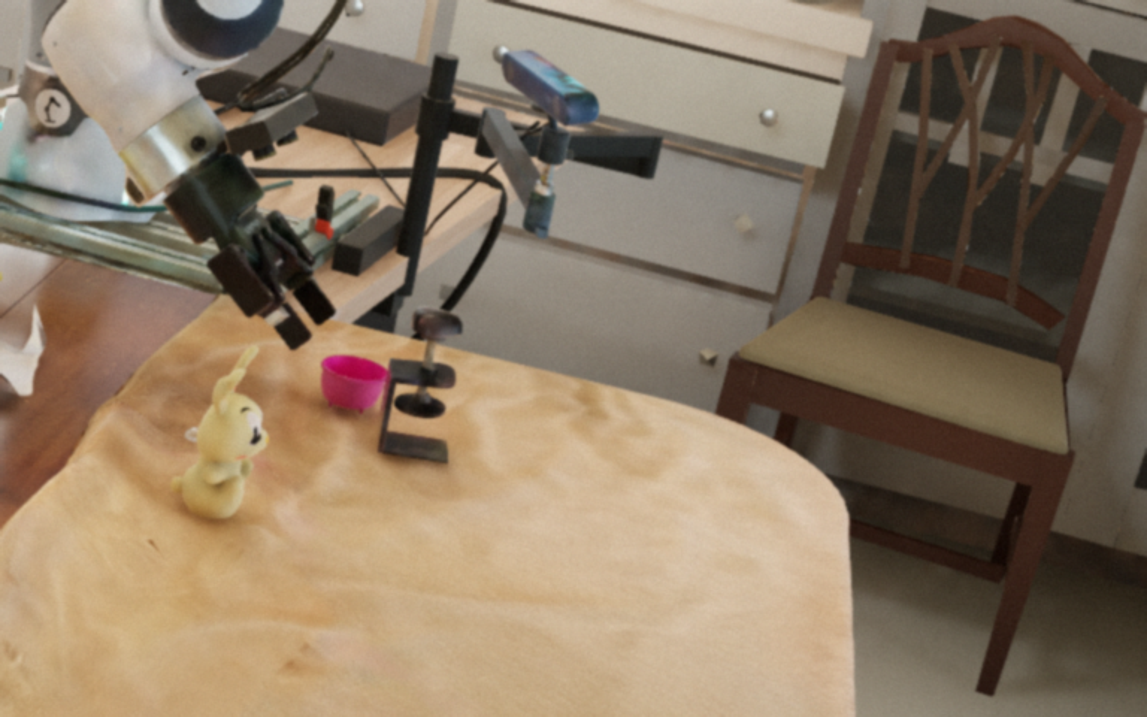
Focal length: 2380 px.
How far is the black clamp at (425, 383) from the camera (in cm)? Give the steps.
Real size ~ 5.7 cm
Opposite edges: (385, 379), (452, 386)
Apparent size = sqrt((452 - 385)**2 + (386 - 379)**2) = 67 px
Distance = focal length * real size / apparent size = 2380 * 5.7 / 67 = 202.5 cm
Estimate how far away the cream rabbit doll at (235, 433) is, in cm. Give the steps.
Real size ~ 5.1 cm
Opposite edges: (203, 419), (264, 447)
Apparent size = sqrt((264 - 203)**2 + (447 - 419)**2) = 67 px
Distance = focal length * real size / apparent size = 2380 * 5.1 / 67 = 181.2 cm
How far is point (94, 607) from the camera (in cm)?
163.7
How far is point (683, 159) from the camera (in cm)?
396.9
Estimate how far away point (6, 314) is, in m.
2.140
